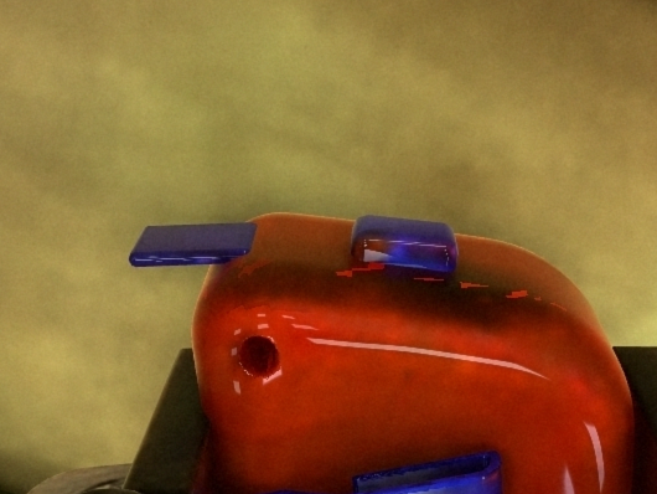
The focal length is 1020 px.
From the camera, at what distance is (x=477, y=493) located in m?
0.113

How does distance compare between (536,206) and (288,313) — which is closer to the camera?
(288,313)

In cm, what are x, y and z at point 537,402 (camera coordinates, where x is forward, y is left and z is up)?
(11.4, -2.3, -1.8)

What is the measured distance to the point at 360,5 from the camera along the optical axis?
0.148 meters

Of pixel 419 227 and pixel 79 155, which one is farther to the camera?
pixel 79 155

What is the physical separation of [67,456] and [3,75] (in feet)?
0.220

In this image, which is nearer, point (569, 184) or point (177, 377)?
point (177, 377)

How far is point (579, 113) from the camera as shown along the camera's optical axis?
152 mm

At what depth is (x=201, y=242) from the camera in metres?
0.125

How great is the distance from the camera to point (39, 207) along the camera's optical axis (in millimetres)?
162

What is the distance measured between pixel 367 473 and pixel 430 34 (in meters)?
0.066

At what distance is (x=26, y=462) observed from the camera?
7.11 inches

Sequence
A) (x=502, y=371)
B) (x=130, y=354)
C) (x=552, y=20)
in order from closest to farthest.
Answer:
(x=502, y=371)
(x=552, y=20)
(x=130, y=354)

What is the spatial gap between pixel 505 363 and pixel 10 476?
105 mm

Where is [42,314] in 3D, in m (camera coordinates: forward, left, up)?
(0.170, 0.047, -0.011)

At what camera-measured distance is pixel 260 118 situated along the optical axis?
0.509 ft

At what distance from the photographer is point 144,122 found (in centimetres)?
15.6

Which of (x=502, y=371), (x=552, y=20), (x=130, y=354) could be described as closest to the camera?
(x=502, y=371)

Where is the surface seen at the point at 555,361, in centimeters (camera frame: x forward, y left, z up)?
(11.4, -2.6, -1.3)

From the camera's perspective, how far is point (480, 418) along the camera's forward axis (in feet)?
0.376

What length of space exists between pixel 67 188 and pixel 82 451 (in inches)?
1.90

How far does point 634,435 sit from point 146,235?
0.212 feet

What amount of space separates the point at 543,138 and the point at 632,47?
19mm
